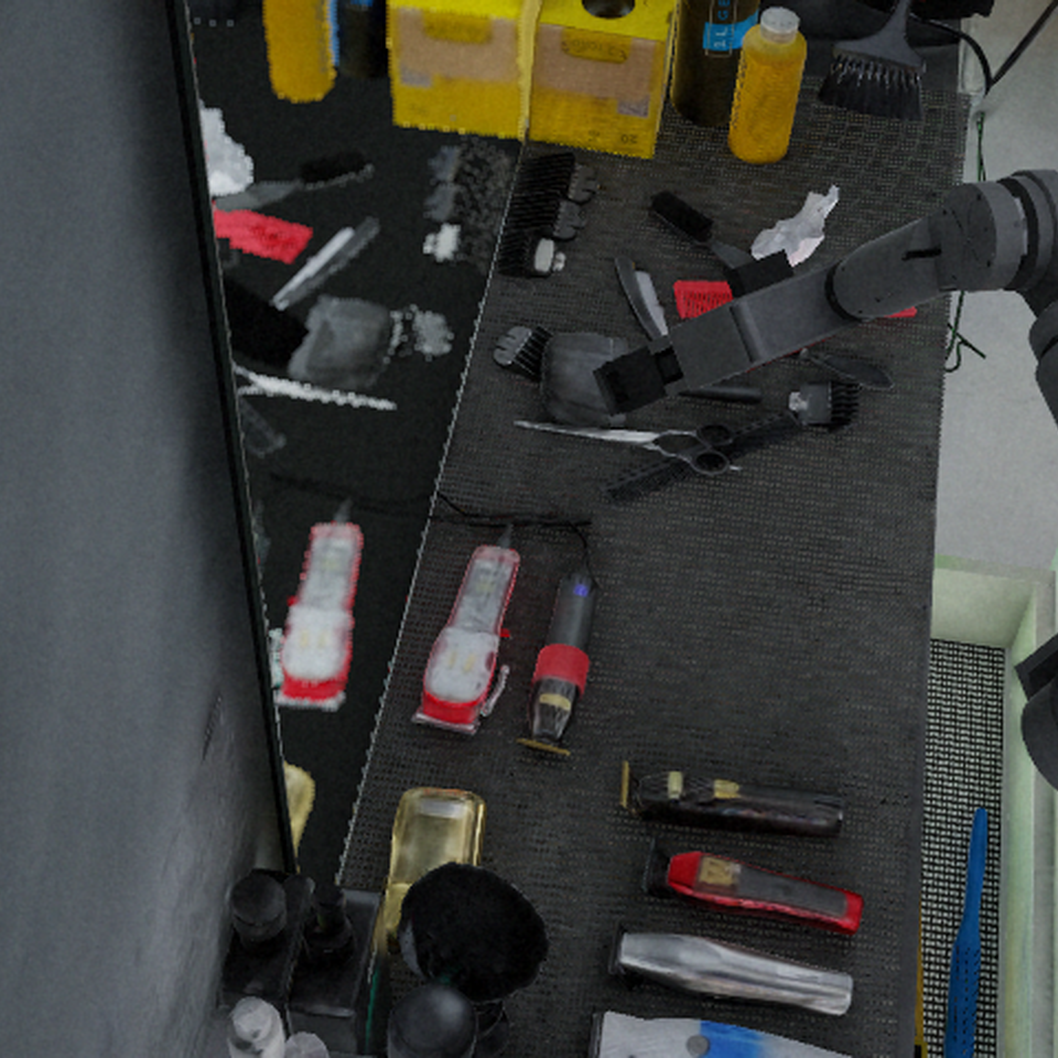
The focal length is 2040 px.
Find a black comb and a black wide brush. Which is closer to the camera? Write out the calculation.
Black comb: at (616, 486), depth ≈ 160.9 cm
Black wide brush: at (895, 102), depth ≈ 177.8 cm
Comparison: 160.9 < 177.8
Closer: black comb
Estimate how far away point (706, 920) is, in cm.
138.1
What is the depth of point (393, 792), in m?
1.429
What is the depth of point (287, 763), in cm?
113.4
